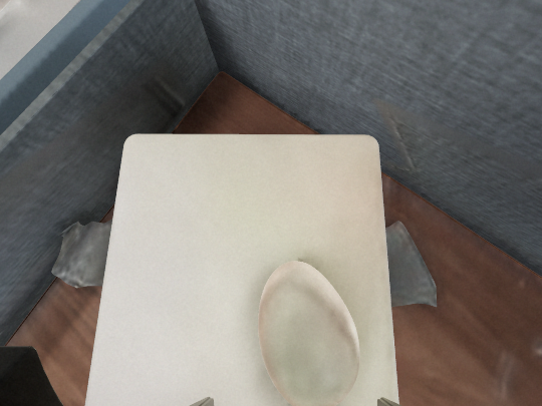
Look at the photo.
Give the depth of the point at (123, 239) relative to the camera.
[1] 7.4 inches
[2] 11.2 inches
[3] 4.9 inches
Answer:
1
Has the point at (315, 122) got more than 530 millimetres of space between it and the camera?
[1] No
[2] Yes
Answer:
1
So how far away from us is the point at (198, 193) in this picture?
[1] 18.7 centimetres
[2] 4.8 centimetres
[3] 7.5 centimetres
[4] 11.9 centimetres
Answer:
1
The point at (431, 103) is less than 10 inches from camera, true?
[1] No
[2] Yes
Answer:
2
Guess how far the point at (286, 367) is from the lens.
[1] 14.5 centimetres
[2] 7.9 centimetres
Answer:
1
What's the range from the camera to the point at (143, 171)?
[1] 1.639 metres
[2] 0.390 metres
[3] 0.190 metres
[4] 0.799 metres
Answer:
3
